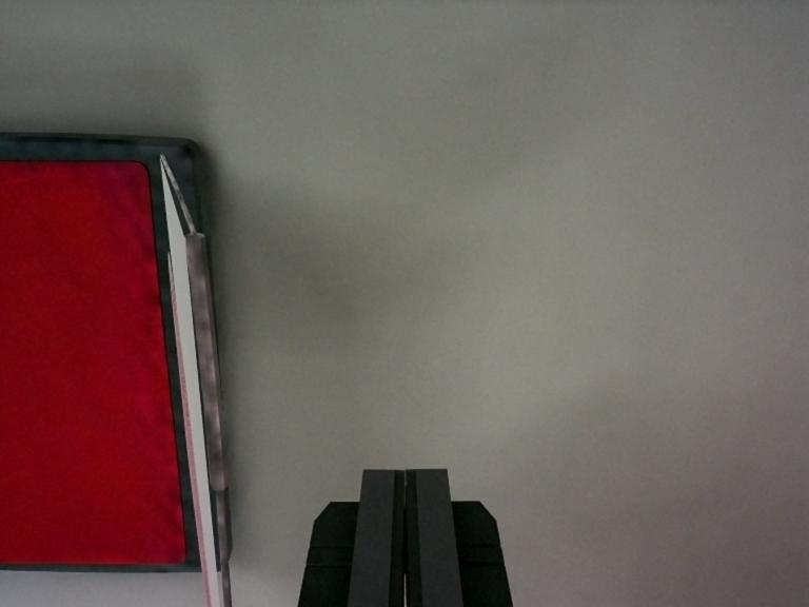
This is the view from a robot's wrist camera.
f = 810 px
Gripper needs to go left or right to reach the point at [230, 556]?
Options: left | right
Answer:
left
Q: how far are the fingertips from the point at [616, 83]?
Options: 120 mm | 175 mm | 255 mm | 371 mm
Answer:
120 mm
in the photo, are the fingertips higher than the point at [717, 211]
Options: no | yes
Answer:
no
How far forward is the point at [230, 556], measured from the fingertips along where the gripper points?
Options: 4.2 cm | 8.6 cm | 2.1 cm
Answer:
8.6 cm
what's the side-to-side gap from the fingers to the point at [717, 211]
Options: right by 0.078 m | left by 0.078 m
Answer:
right by 0.078 m
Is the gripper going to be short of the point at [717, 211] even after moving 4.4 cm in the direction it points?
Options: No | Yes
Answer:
Yes
